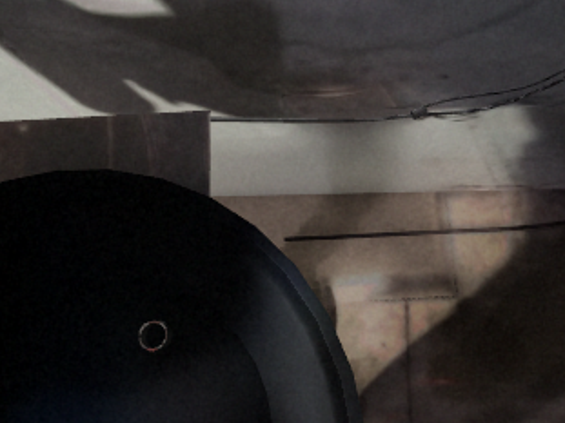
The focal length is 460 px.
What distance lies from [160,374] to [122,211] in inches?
2.62

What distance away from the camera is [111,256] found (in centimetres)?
18.6

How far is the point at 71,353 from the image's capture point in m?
0.190

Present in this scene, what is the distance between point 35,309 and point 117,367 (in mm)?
43

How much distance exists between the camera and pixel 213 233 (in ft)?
0.525

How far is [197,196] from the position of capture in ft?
0.519

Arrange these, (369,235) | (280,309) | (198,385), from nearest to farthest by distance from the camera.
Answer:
(280,309) < (198,385) < (369,235)

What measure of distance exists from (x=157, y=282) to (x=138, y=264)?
0.036ft

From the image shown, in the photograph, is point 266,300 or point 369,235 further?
point 369,235

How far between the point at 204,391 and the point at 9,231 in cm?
9.3

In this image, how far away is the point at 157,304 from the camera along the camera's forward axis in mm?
191

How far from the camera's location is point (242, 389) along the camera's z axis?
0.580 feet

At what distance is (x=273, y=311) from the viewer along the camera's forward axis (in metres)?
0.158

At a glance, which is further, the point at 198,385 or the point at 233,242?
the point at 198,385

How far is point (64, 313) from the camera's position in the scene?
19.5 cm

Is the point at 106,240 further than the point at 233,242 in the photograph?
Yes

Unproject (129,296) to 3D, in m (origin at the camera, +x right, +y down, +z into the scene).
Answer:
(-0.063, 0.036, 0.194)

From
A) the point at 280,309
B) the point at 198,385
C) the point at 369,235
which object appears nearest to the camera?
the point at 280,309

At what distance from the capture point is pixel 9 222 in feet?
0.568

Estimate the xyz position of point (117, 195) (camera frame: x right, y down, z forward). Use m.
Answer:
(-0.057, -0.005, 0.166)

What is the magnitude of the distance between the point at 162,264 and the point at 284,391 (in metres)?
0.068

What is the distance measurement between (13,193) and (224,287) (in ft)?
0.260

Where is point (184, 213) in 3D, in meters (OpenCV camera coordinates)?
(-0.033, 0.001, 0.161)
